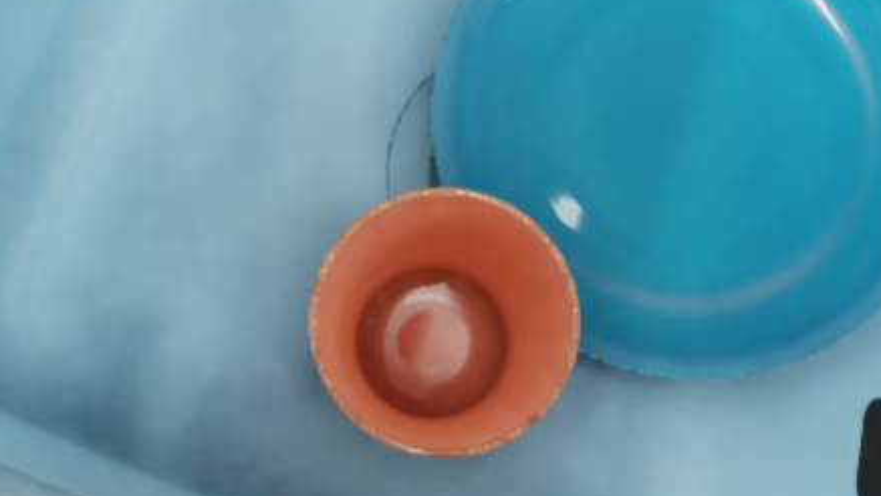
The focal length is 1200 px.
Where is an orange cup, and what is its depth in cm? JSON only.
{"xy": [442, 341], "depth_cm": 23.0}
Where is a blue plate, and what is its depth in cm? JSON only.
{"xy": [680, 178], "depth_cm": 23.2}
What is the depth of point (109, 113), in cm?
23.6
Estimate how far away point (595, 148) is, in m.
0.233
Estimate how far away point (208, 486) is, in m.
0.224
